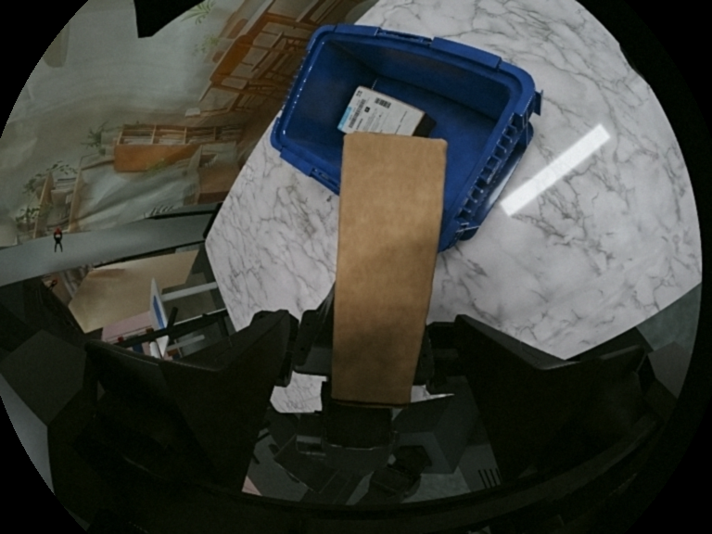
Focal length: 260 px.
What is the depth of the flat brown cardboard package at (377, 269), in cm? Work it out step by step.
Physical size ≈ 3.1 cm
Edges: (336, 267), (433, 274)
Size in the image = √((433 - 336)² + (274 - 267)²) = 97 px
Distance = focal length · physical size / size in the image = 260 · 3.1 / 97 = 8.3 cm
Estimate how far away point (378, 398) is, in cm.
9.6
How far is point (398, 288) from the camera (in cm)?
8.3
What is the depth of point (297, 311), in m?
0.60
